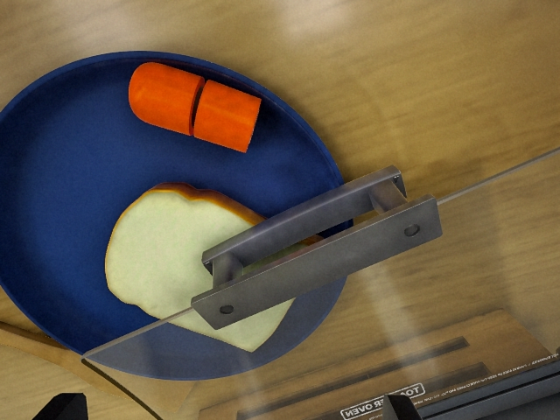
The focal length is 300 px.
the spot at pixel 232,253 vs the spot at pixel 143,173 nearest fingers: spot at pixel 232,253
horizontal and vertical fingertip correction for the spot at pixel 415,239 (centimetres; positive means left and down): -8, -4
the spot at pixel 415,239 forward separation from the jaw tips along the gripper's axis (centimetres): 6
